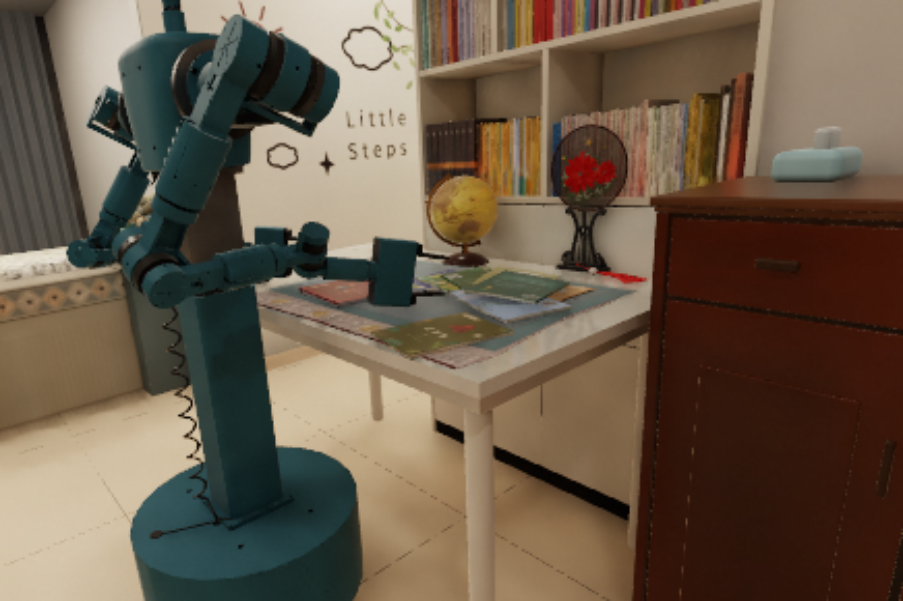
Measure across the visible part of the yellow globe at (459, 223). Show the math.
True span ≈ 27.4 cm
Edge pixels: (452, 265), (467, 176)
Span in the image = √((467 − 452)² + (265 − 176)²) = 90 px
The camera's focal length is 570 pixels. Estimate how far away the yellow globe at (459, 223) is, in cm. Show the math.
Distance = focal length × true span / span in the image = 570 × 27.4 / 90 = 173.5 cm
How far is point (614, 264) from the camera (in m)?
1.541
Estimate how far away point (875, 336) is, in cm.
81.4
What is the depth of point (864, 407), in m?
0.842
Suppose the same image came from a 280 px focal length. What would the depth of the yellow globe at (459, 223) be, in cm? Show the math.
Distance = focal length × true span / span in the image = 280 × 27.4 / 90 = 85.2 cm
